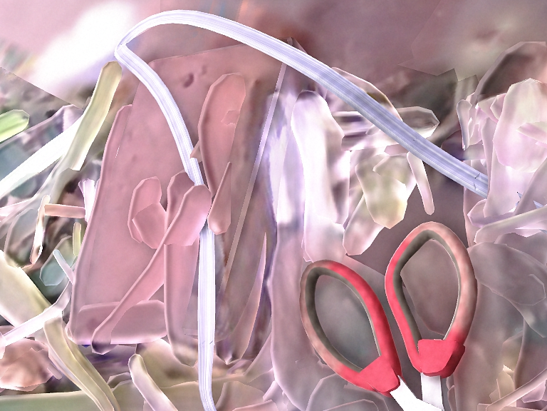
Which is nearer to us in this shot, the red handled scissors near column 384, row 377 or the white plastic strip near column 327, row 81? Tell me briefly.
the red handled scissors
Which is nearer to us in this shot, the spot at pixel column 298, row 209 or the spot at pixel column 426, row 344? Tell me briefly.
the spot at pixel column 426, row 344
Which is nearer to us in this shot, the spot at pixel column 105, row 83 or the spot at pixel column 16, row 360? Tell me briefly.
the spot at pixel column 16, row 360
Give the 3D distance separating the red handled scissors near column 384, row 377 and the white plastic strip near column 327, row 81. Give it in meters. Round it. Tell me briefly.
Roughly 0.17 metres in a straight line.
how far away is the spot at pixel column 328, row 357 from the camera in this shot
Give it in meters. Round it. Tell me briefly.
Looks like 0.39 metres.
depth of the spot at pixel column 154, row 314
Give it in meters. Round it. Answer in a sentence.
It's roughly 0.41 metres from the lens.
